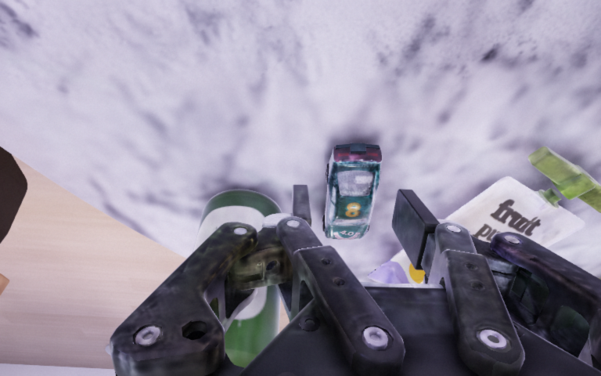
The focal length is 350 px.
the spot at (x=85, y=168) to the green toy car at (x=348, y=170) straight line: 14.0 centimeters
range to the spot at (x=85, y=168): 18.6 centimeters
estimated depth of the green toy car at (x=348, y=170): 16.7 centimeters
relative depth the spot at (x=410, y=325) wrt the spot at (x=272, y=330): -6.7 centimeters
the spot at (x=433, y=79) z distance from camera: 14.7 centimeters
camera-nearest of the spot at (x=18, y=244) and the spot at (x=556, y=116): the spot at (x=556, y=116)
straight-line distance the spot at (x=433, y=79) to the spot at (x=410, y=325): 10.5 centimeters
